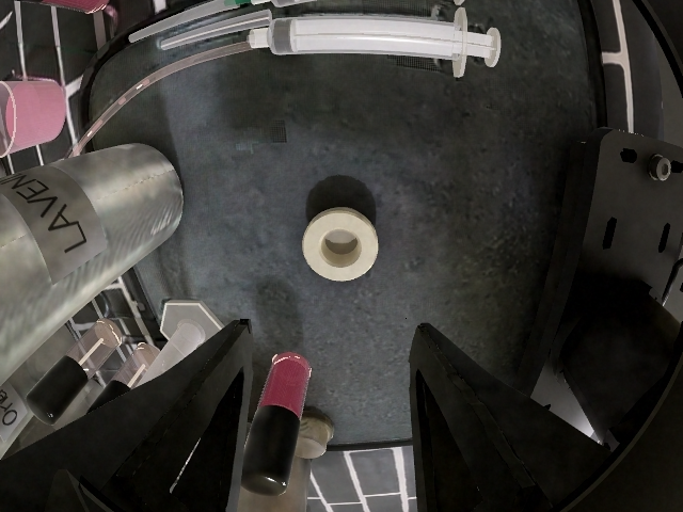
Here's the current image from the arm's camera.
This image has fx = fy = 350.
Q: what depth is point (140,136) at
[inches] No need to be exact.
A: The distance between the lens and point (140,136) is 6 inches.
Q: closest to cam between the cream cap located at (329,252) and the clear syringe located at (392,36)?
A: Of the clear syringe located at (392,36) and the cream cap located at (329,252), the one nearer the lens is the clear syringe.
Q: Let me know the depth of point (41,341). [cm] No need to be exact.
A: Point (41,341) has a depth from the camera of 8 centimetres.
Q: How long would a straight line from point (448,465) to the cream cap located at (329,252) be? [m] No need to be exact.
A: Straight-line distance, point (448,465) to the cream cap located at (329,252): 0.11 metres.
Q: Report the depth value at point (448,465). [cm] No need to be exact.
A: Measured from the camera, point (448,465) is 8 centimetres away.
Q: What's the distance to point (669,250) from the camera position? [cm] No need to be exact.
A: Along the camera's viewing axis, point (669,250) is 12 centimetres out.
